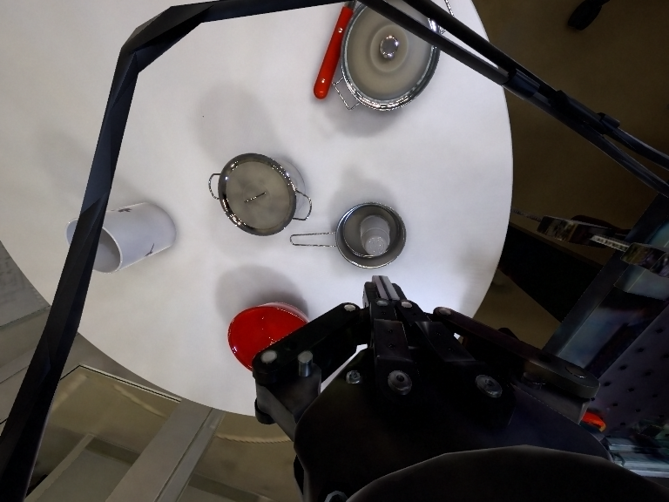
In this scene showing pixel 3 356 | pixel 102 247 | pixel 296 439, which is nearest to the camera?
pixel 296 439

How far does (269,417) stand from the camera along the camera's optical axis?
8.4 centimetres

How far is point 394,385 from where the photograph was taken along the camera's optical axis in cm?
6.5

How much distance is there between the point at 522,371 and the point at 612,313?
0.25 m

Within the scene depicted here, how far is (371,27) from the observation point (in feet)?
0.73

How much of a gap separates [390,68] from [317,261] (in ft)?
0.86

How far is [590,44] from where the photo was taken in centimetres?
76.5

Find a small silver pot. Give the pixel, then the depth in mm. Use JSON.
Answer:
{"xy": [435, 60], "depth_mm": 234}

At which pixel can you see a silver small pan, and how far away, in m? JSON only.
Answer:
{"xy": [351, 235], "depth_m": 0.356}

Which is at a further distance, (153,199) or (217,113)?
(153,199)

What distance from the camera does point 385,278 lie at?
158 mm

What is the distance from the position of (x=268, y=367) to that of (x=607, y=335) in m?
0.35

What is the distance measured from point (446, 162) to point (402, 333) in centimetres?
28.2

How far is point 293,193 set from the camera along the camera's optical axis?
275 mm

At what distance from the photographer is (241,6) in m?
0.07

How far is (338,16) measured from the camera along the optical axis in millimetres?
260

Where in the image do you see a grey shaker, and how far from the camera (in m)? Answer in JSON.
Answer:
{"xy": [376, 234], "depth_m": 0.280}

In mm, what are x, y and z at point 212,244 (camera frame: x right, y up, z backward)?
(-209, 11, -397)

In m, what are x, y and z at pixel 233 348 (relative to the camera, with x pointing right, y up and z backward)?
(-0.178, -0.170, -0.407)

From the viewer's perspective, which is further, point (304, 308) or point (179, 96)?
point (304, 308)
